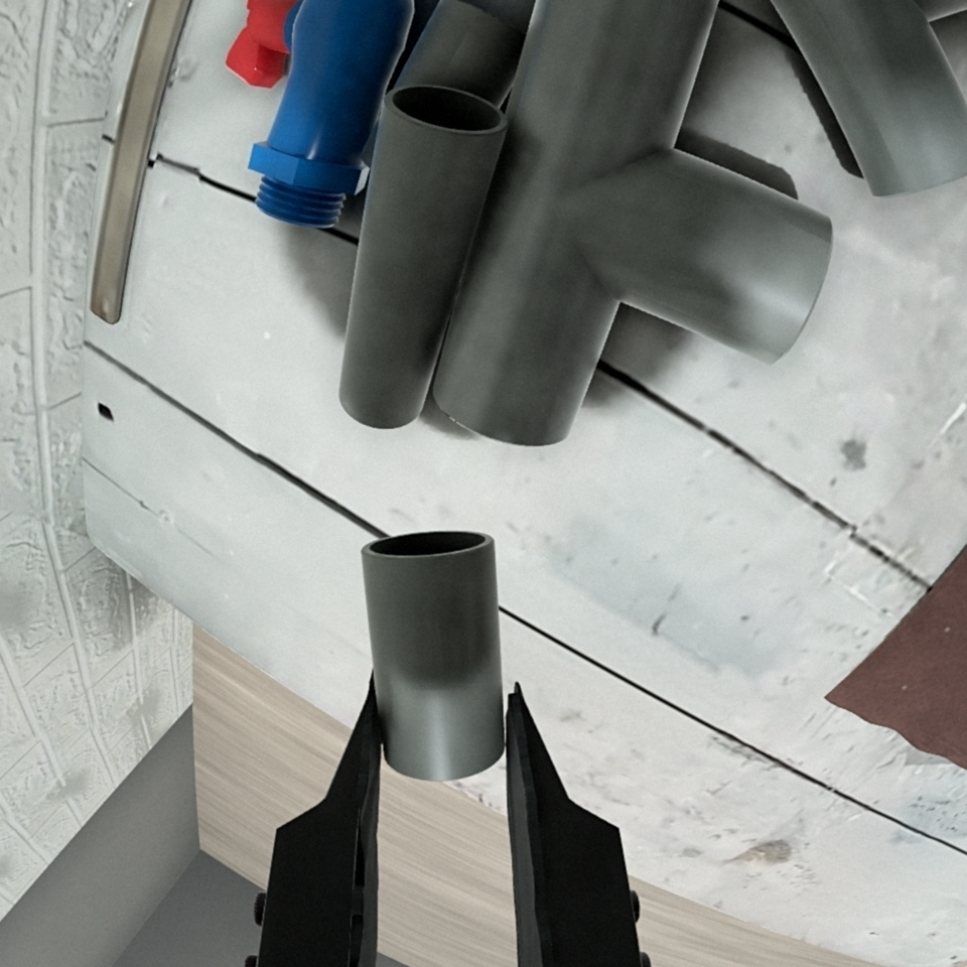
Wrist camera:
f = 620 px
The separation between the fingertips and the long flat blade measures 18.5 cm.
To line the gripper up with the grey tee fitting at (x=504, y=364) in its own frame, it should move 1.2 cm right and 4.7 cm up.
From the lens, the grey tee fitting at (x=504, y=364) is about 11.4 cm away.
